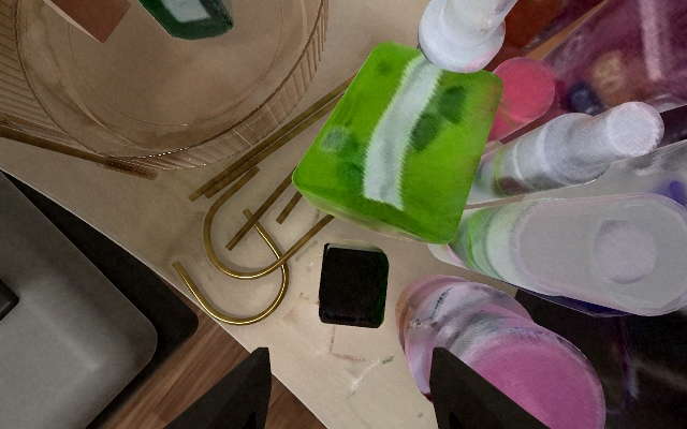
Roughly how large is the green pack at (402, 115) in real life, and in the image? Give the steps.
Actual size ~ 9.9 cm
Endpoints: (365, 229), (423, 54)
Size in the image = sqrt((423 - 365)**2 + (229 - 54)**2) = 184 px
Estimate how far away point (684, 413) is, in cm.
11.1
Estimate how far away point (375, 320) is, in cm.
11.6
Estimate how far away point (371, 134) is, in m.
0.141
